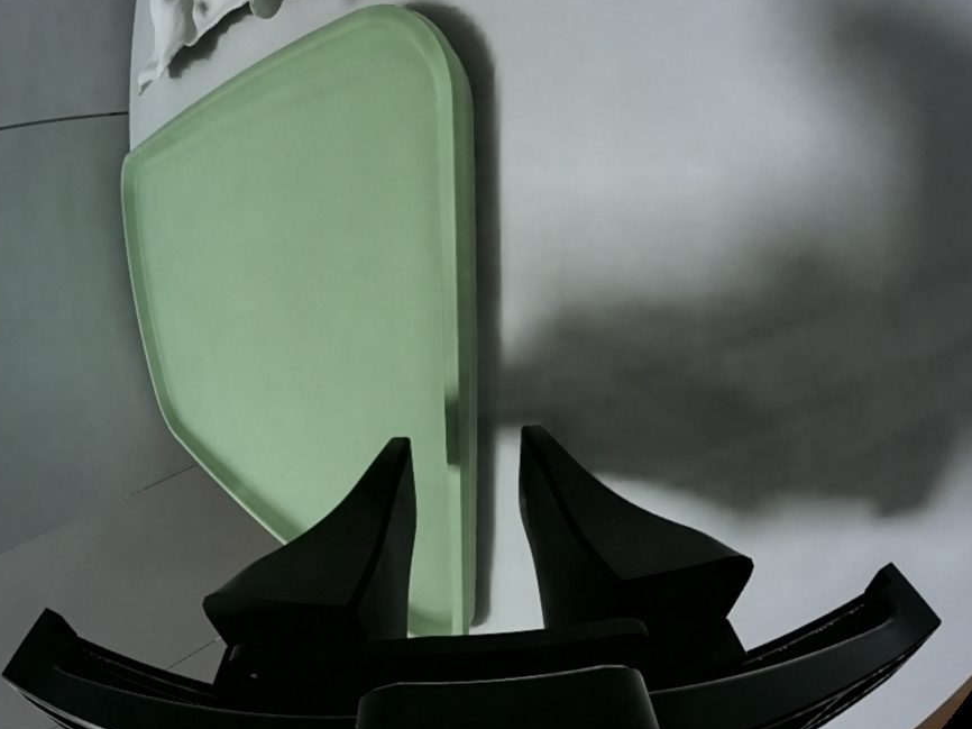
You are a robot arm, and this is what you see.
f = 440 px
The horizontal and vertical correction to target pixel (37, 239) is 386 mm left and 56 mm up.
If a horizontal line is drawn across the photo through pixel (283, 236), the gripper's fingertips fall below it.
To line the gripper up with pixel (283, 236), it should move 73 mm left and 50 mm up.
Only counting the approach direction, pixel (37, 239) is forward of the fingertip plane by 193 mm.
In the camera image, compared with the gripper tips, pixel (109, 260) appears higher.
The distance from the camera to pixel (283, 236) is 174 mm.
